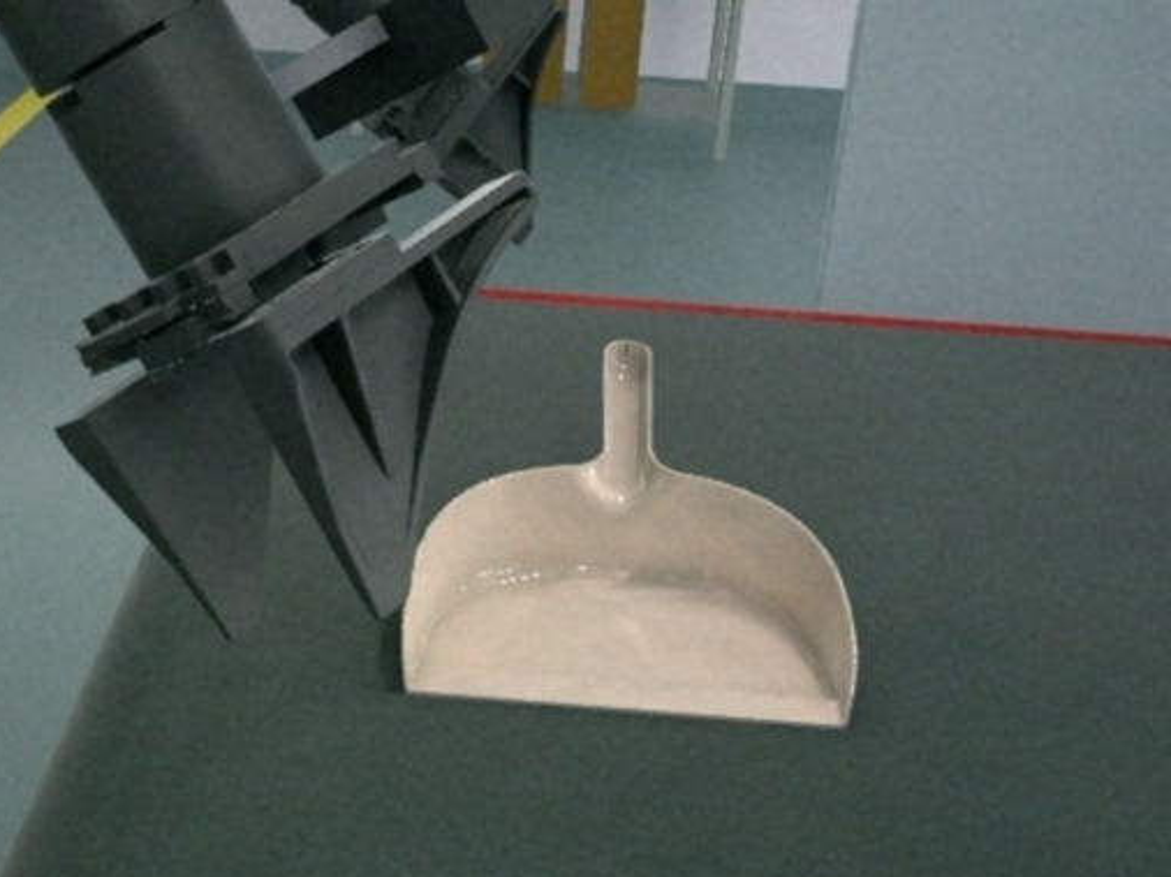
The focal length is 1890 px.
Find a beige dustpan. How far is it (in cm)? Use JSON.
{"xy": [561, 588], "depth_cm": 106.8}
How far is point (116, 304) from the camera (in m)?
0.504
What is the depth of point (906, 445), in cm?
129.2
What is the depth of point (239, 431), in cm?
56.0
